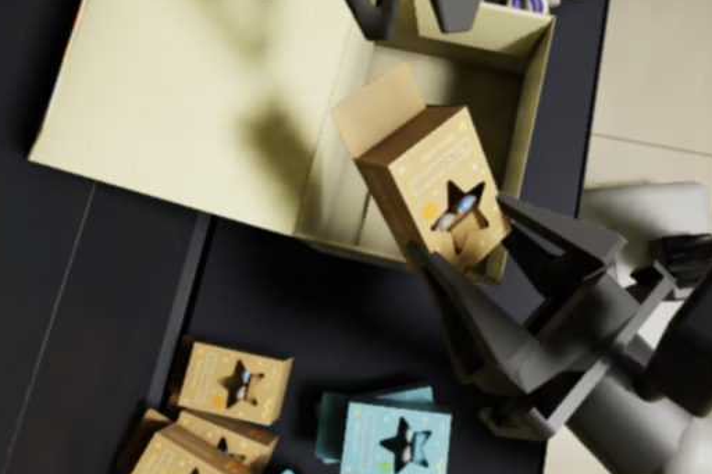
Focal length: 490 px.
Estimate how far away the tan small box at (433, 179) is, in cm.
24.5
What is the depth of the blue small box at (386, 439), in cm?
39.2
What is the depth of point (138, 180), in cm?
28.6
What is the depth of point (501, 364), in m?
0.201
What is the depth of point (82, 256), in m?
0.307
